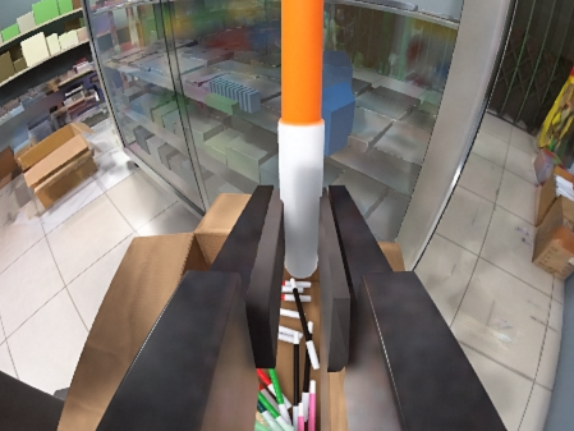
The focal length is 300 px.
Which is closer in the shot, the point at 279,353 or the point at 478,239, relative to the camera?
the point at 279,353

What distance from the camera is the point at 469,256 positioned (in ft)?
3.44

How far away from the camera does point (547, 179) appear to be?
1.14 metres

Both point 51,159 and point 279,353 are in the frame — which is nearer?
point 279,353

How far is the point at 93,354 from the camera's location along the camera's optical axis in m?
0.25

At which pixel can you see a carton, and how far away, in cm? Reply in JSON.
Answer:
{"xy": [565, 216], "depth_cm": 95.2}

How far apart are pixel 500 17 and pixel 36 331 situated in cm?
152.1

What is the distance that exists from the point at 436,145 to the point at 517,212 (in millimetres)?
1332

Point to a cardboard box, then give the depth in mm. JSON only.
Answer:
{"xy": [63, 146], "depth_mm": 1240}

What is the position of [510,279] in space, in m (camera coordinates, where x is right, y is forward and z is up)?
(0.908, 0.950, -0.273)

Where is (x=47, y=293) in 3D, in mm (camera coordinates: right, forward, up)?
(-1025, 952, -339)

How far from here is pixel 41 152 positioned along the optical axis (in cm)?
133.2

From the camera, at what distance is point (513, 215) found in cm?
118.9

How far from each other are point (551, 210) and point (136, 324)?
5.052 feet

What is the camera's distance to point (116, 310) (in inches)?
11.57

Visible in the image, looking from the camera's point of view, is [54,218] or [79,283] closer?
[79,283]

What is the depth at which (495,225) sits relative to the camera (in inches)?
45.31

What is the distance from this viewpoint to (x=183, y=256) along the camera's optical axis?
0.36 m
